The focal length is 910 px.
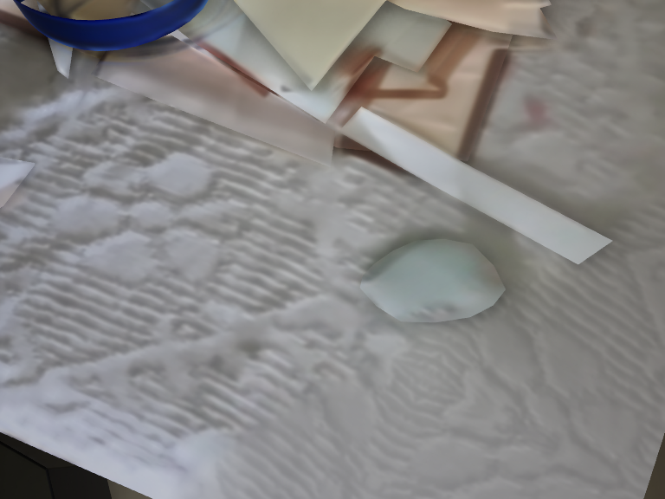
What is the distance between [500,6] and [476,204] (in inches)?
4.27

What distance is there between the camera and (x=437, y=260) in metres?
0.47

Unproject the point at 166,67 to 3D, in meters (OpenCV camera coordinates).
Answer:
(-0.091, -0.100, 0.500)

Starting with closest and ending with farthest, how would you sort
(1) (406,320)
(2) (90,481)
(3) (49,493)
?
(1) (406,320)
(3) (49,493)
(2) (90,481)

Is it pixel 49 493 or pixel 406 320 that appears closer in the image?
pixel 406 320

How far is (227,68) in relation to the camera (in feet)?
1.63

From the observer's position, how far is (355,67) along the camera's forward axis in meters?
0.49

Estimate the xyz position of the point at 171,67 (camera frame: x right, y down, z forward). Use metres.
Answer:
(-0.088, -0.100, 0.500)

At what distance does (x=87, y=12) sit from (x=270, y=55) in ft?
0.36

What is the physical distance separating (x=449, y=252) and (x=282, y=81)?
0.426 ft

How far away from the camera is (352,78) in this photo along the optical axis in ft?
1.62

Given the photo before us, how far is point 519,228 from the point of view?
0.48m

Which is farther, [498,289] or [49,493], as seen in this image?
[49,493]

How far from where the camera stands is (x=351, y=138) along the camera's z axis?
0.49 metres

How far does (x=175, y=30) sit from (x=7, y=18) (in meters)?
0.10

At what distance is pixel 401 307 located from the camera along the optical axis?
0.47m

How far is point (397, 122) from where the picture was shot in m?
0.49
